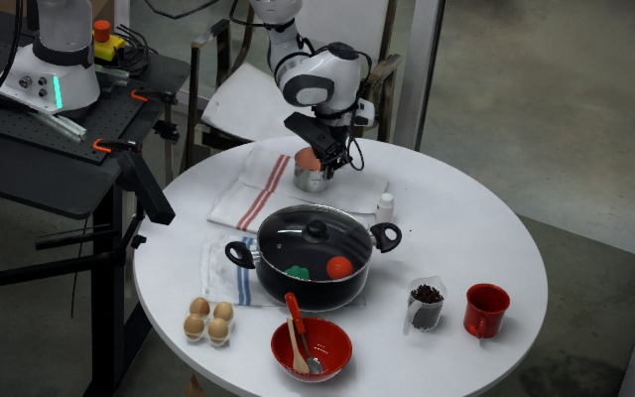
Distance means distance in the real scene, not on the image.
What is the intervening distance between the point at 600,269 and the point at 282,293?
1.623 meters

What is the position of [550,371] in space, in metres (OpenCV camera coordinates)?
(0.640, 0.476, 3.883)

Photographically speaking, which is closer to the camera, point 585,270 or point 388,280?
point 388,280

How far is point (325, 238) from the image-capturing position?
293.3 cm

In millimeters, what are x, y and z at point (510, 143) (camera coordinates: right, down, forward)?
(642, -183, 4700)

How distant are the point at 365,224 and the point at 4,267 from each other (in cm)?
128.1

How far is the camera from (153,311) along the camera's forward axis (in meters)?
2.911

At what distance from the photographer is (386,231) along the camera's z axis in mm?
3180

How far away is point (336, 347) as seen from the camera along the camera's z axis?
2.849 metres

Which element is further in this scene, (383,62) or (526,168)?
(526,168)

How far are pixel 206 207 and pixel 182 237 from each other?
118 millimetres

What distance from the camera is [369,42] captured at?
417.0 cm

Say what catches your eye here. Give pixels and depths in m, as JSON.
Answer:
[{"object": "measuring cup", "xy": [417, 315], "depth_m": 2.912}, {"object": "black pot", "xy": [307, 293], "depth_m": 2.887}, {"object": "clear glass lid", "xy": [340, 242], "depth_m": 2.938}]

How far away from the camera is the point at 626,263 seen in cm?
427.8

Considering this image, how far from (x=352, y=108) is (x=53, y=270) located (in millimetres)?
810

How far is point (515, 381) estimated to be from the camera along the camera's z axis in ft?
12.596

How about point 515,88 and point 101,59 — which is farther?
point 515,88

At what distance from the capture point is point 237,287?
2.980 m
